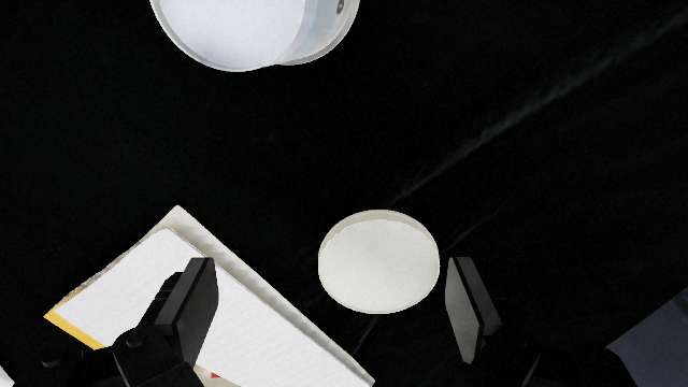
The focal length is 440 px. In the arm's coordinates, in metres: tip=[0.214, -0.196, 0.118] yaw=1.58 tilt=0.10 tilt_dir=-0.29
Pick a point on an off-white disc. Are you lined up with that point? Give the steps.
Off-white disc: at (396, 248)
Going straight down, the gripper lands at: (341, 155)
Error right in the image ~ 0.034 m
Error up in the image ~ -0.057 m
Image right, in the arm's axes = (cos(yaw), sin(yaw)) = (cos(1.58), sin(1.58)) = (-0.009, 1.000)
Image up, in the arm's axes = (-sin(yaw), cos(yaw)) = (-1.000, -0.009)
Move = error right * image right + error up * image up = 0.034 * (-0.009, 1.000) + (-0.057) * (-1.000, -0.009) = (0.057, 0.035) m
Goal = tip + move = (0.214, -0.196) + (0.057, 0.035) = (0.271, -0.161) m
Length of the move = sqrt(0.057**2 + 0.035**2) = 0.067 m
Lined up (within 0.02 m)? 0.067 >= 0.02, so no
